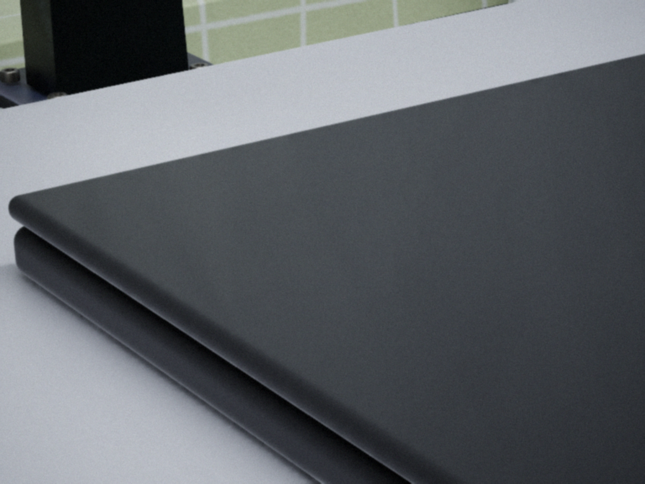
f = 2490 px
<question>How far is point (187, 169) to point (399, 103), in inches? Roughly is fine. Answer in a sentence.</question>
<answer>It comes to 5 inches.</answer>
<question>Tell me how much more distant point (187, 169) is than point (572, 304). Report lengths in inches. Roughly is fine. Tell me briefly.</question>
<answer>Estimated 4 inches.</answer>
<question>Looking at this photo, what's the depth of point (320, 427), in inches? Roughly is fine. Answer in a sentence.</question>
<answer>I'd say 18 inches.</answer>
<question>Which one is more distant from the lens: point (387, 309) or point (399, 103)? Answer in a sentence.</question>
<answer>Point (399, 103) is the more distant one.</answer>
<question>Depth of point (532, 125) from the viewer, in inches? Roughly is fine. Answer in a sentence.</question>
<answer>It's about 23 inches away.</answer>
